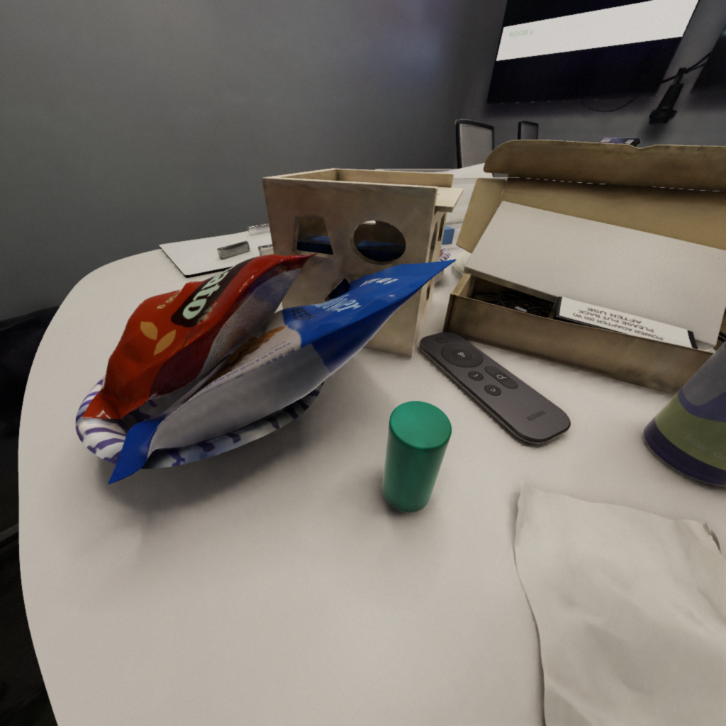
The camera sees the red snack bag @ (x=210, y=308) at a depth of 6 inches.
The distance between the camera and the surface at (x=248, y=537) comes out to 6 inches.
The extra depth of the dark grey remote @ (x=521, y=420) over the green block @ (x=407, y=478) is 3 inches.
As for the surface at (x=14, y=10) and the surface at (x=472, y=535), the farther away is the surface at (x=14, y=10).
The direct distance between the red snack bag @ (x=210, y=308) and the green block @ (x=407, y=478) works out to 5 inches.
